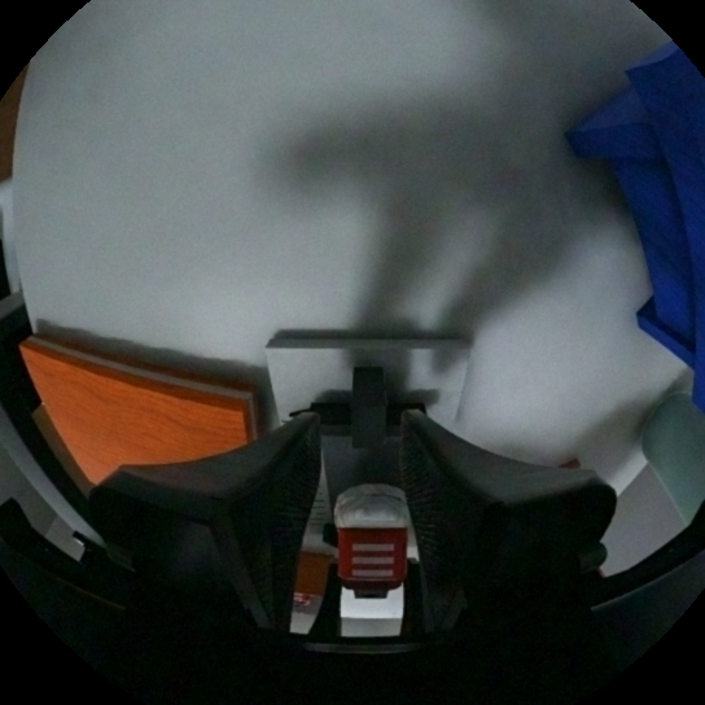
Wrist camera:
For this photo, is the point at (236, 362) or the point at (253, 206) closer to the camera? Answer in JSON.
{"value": "point at (253, 206)"}

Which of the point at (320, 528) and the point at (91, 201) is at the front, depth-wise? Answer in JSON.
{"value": "point at (91, 201)"}

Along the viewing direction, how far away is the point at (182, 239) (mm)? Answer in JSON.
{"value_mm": 102}

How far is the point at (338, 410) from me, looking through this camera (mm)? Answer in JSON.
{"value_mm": 124}

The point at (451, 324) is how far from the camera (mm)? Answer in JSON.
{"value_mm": 117}

